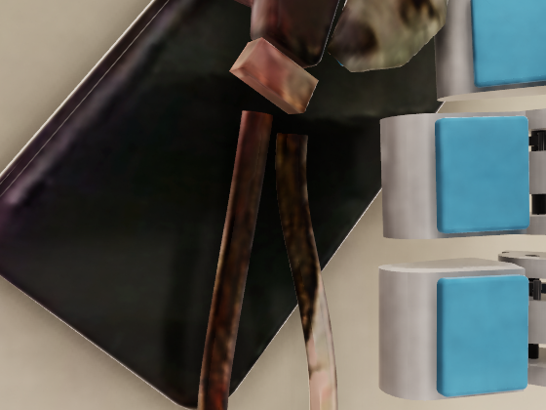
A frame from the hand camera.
The point at (540, 82) appears at a camera distance of 127 mm.
The photo places the point at (224, 370) at a depth of 119 mm.
The depth at the point at (207, 192) is 133 mm.
